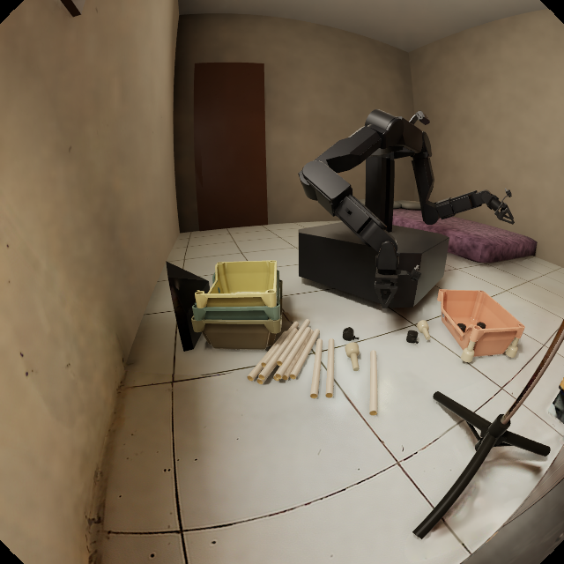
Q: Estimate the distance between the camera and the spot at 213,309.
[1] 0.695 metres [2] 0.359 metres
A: 1
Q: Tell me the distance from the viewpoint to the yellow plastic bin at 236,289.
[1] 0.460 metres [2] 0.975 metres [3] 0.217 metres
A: 2
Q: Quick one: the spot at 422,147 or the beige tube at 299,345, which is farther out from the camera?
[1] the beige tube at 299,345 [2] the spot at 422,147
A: 2
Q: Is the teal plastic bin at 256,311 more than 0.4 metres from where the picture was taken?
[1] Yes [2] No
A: 1
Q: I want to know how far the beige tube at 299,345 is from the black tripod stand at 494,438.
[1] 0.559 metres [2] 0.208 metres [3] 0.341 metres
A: 1
